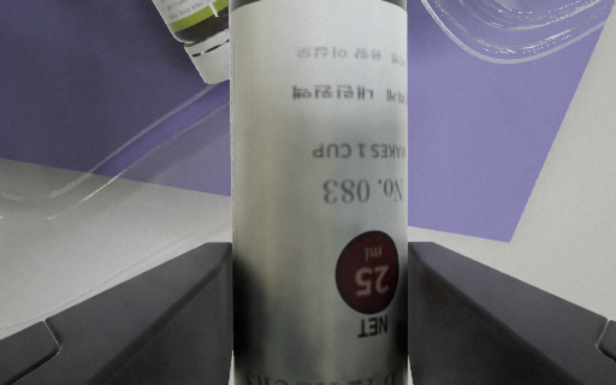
what depth is the surface at 496,165 at
Answer in centimetres.

23 centimetres

What distance is the surface at 242,24 from the camera at in centimetres?

8 centimetres

depth from camera for the surface at 253,380
Answer in centimetres.

8 centimetres

